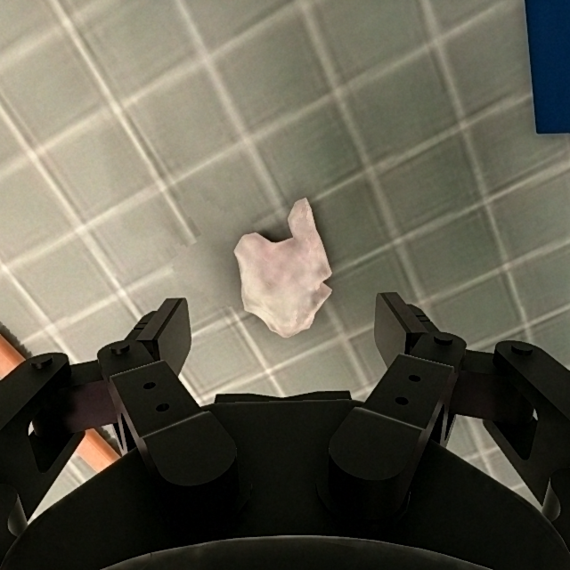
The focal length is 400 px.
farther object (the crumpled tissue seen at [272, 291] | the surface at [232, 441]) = the crumpled tissue seen at [272, 291]
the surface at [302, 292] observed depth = 0.19 meters
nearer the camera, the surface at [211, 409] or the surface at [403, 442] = the surface at [403, 442]
